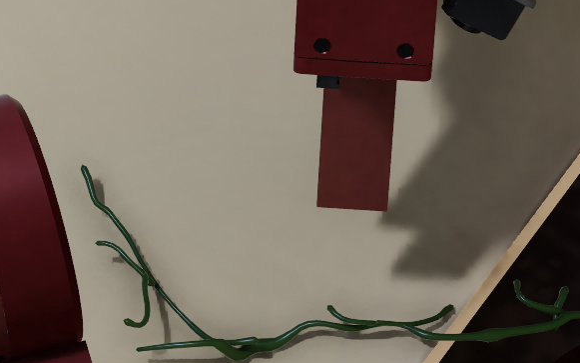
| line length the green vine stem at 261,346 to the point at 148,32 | 0.5ft |
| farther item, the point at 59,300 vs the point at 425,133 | The point at 425,133 |
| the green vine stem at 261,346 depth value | 3.8ft |
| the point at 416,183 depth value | 3.9ft |
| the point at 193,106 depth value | 4.0ft |
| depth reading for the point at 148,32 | 4.0ft |
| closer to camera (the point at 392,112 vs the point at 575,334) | The point at 392,112 |
